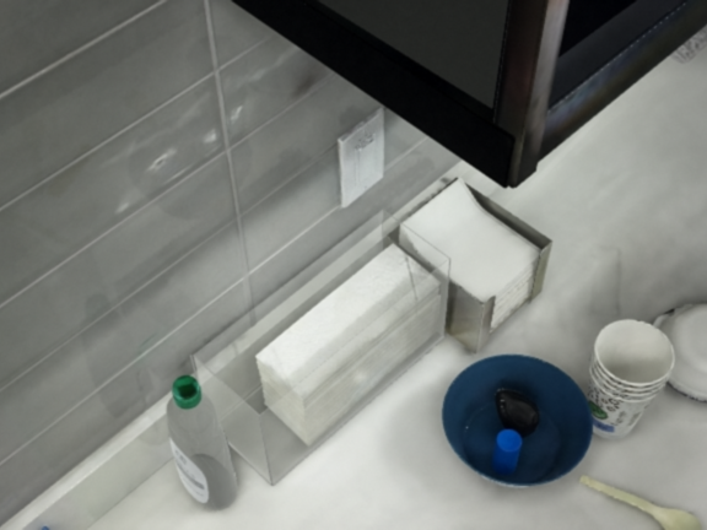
### Which sits closer to the camera, the clear dish soap bottle at (x=197, y=442) or the metal napkin holder at (x=474, y=324), in this frame? Answer in a sentence.
Comparing the clear dish soap bottle at (x=197, y=442) with the metal napkin holder at (x=474, y=324), the nearer to the camera is the clear dish soap bottle.

### How far into the scene is point (x=506, y=270), counting from the camera? No need to be exact. Answer in a sentence.
Point (x=506, y=270) has a depth from the camera of 4 ft.

### does the camera sit more than 9 ft from point (x=465, y=328)
No

### Determine whether point (x=491, y=395) or point (x=59, y=114) is closer to the camera. Answer in a sentence.
Between point (x=59, y=114) and point (x=491, y=395), the nearer to the camera turns out to be point (x=59, y=114).

### Would you say point (x=174, y=367) sits under 8 ft away from the camera?
Yes

